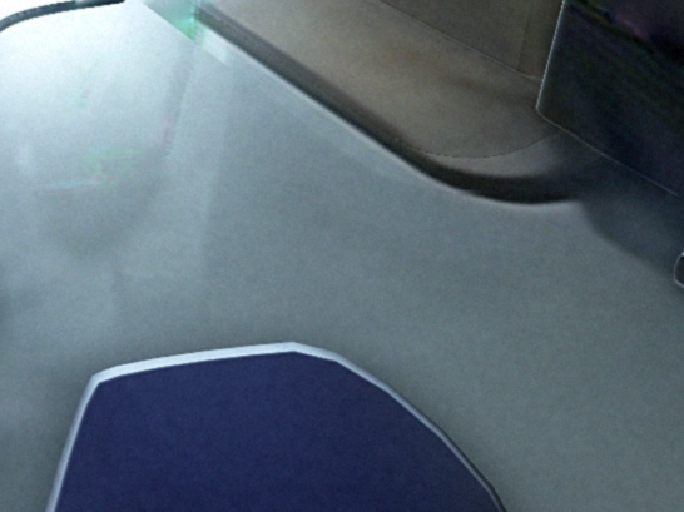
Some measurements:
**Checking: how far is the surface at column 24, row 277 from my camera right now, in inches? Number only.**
4.5

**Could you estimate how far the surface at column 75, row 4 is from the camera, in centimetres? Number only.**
18.5

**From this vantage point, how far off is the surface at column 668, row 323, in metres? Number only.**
0.109

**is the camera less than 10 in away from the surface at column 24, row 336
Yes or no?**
Yes

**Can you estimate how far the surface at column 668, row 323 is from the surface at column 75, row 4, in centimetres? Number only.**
15.4

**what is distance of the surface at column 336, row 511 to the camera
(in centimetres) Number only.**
6.3

